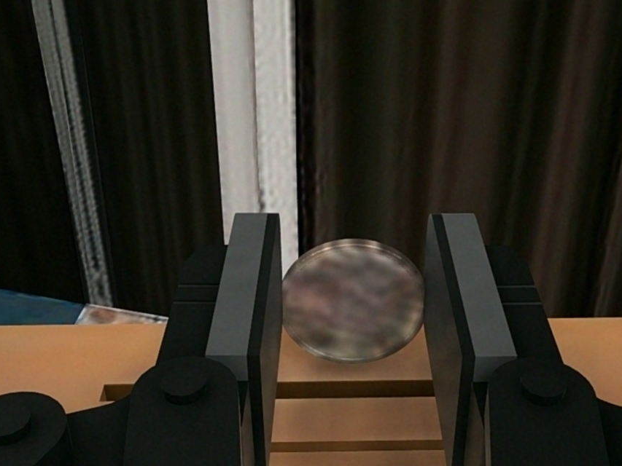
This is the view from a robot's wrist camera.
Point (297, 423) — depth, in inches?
5.9 inches
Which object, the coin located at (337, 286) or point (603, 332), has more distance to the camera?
point (603, 332)
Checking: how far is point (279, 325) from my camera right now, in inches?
5.5 inches
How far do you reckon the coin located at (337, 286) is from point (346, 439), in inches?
1.0 inches
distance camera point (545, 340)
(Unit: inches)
4.5 inches
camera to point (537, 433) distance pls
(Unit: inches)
3.6 inches
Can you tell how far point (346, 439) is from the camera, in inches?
5.7 inches
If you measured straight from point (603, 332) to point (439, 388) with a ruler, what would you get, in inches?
2.2 inches
